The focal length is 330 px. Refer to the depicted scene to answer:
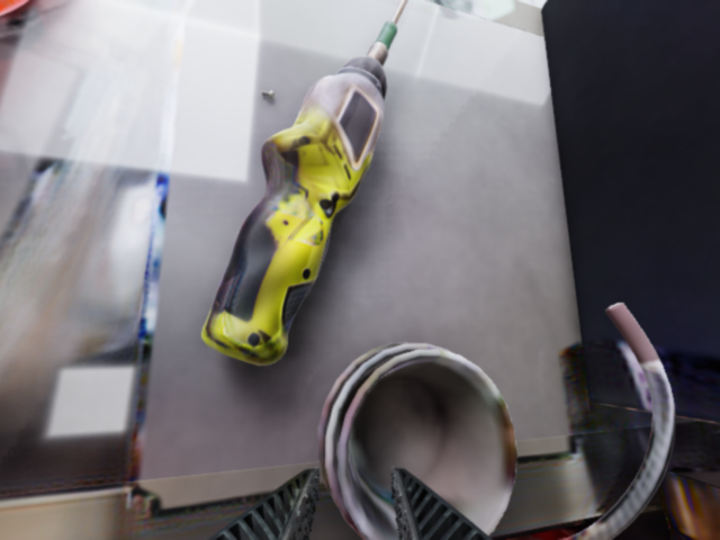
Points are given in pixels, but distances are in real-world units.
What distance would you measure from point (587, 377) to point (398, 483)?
23.3 centimetres

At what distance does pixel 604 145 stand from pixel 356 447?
0.964 ft

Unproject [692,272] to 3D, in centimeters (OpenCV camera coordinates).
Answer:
(20.4, 0.2, 19.3)

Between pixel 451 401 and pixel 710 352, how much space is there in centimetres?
15.4

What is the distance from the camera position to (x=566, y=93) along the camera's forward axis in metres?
0.304

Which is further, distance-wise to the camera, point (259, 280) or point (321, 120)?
point (321, 120)

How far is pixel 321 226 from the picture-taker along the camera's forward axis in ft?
0.624

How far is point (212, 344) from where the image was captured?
16.8 centimetres

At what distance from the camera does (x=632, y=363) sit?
0.221 meters

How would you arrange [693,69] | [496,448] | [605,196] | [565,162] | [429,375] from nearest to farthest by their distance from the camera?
[496,448] < [429,375] < [693,69] < [605,196] < [565,162]

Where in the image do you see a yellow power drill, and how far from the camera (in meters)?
(318,172), 0.188 meters

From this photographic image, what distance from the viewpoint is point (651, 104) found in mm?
226

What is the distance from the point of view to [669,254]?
206 mm

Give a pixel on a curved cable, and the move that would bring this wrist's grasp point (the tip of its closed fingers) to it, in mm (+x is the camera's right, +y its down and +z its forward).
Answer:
(619,314), offset (153, -44, 75)

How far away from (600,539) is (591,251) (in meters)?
0.202

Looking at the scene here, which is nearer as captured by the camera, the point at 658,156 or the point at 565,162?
the point at 658,156

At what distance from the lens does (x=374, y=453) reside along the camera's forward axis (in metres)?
0.173

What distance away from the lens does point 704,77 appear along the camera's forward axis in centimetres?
19.7

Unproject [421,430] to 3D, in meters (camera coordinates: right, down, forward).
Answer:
(0.034, 0.090, 0.182)
